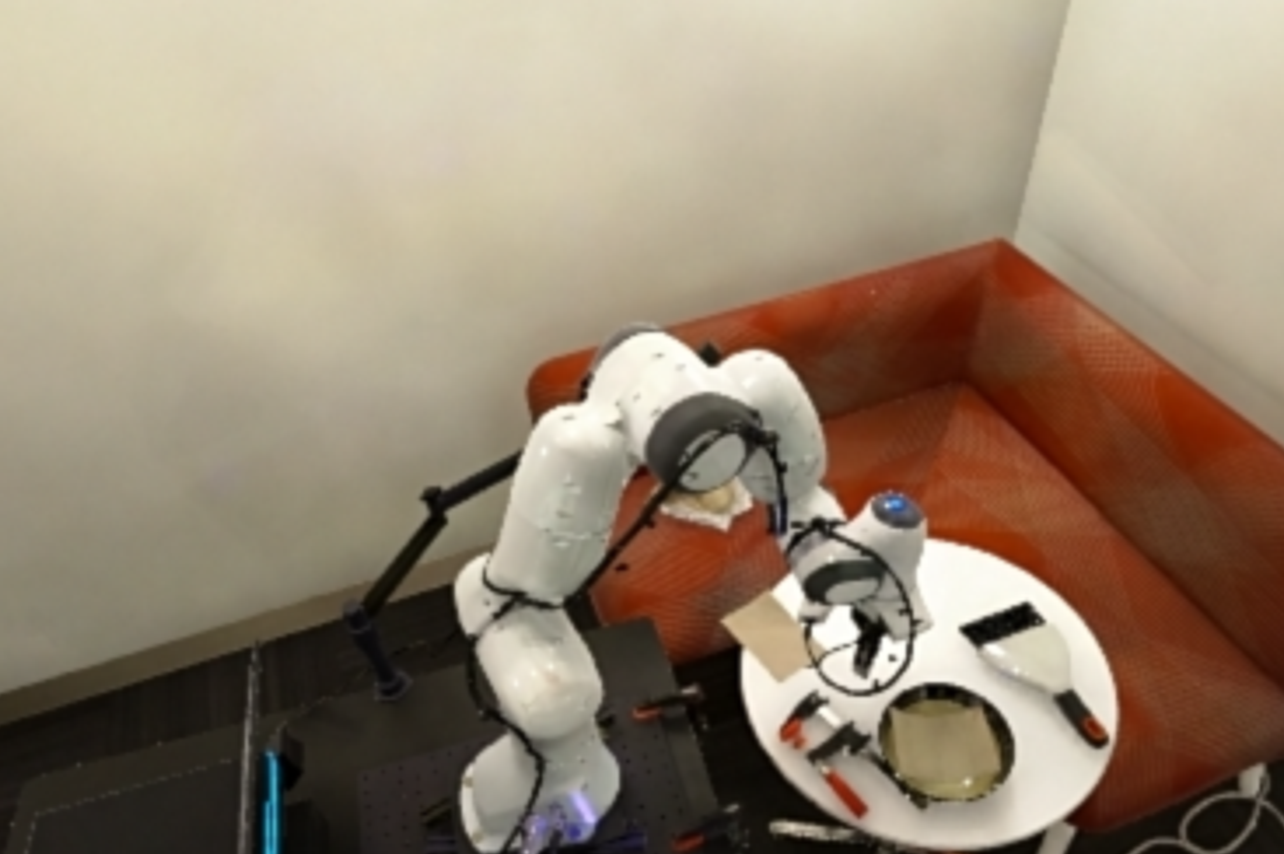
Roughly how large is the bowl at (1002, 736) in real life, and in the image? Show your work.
Physical span ≈ 19.8 cm
Opposite edges: (879, 743), (1013, 743)
Apparent span = 1013 − 879 = 134 px
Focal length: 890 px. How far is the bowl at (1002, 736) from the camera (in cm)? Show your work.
Distance = focal length × physical span / apparent span = 890 × 19.8 / 134 = 131.5 cm
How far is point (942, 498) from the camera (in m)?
2.135
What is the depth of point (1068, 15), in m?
2.162
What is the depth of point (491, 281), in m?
2.082
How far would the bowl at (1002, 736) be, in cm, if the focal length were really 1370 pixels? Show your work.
Distance = focal length × physical span / apparent span = 1370 × 19.8 / 134 = 202.4 cm
